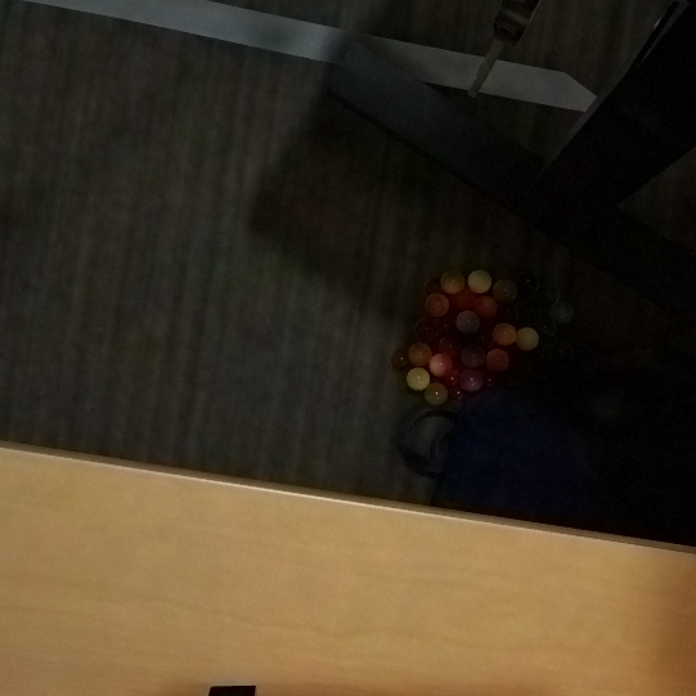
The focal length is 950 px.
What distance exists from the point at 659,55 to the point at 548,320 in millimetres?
538

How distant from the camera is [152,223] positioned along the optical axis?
1158 millimetres

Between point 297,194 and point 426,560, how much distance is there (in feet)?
2.661

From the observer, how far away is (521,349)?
112.5cm

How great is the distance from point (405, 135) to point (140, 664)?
0.788 meters

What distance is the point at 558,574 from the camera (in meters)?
0.404

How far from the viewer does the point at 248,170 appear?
1163mm

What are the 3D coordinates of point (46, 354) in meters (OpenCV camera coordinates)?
(-0.360, 0.009, 1.148)

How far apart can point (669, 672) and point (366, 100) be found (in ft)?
2.630

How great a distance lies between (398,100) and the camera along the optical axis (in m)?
1.081

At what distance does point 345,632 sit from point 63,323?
0.835 metres

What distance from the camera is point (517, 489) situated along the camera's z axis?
3.318ft

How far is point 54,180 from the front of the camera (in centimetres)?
115.8

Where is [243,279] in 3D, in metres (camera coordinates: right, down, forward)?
(-0.124, -0.080, 1.156)

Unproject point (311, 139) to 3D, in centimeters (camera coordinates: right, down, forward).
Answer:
(-4.2, -24.5, 116.6)

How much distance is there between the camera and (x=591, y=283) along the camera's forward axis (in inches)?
45.78

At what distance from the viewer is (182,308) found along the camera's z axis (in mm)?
1153
